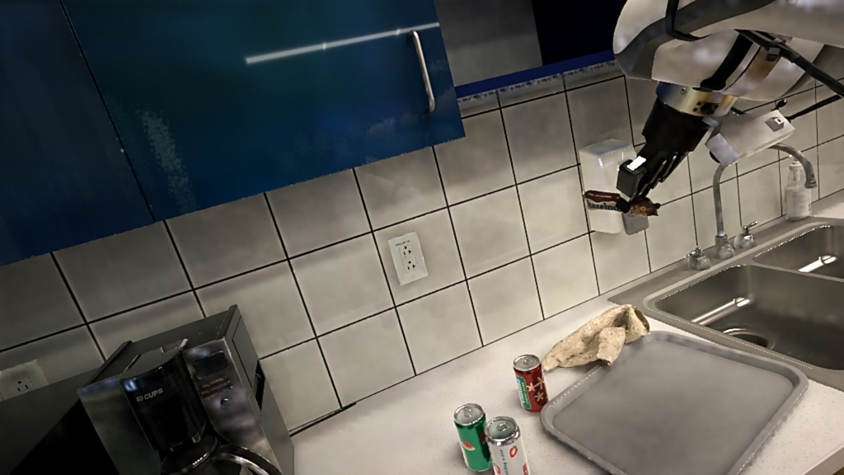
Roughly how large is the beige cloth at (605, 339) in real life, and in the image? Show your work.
Physical size ~ 22.5 cm
Opposite edges: (564, 367), (643, 314)
Size in pixels = sqrt((643 - 564)**2 + (367 - 314)**2) = 95 px
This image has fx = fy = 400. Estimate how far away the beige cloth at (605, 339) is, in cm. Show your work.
Distance from the camera = focal length * physical size / size in pixels = 400 * 22.5 / 95 = 94.7 cm
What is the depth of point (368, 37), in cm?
54.1
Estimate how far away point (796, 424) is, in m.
0.64
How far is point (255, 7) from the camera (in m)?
0.49
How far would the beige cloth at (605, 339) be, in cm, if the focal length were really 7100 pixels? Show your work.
Distance from the camera = focal length * physical size / size in pixels = 7100 * 22.5 / 95 = 1681.6 cm
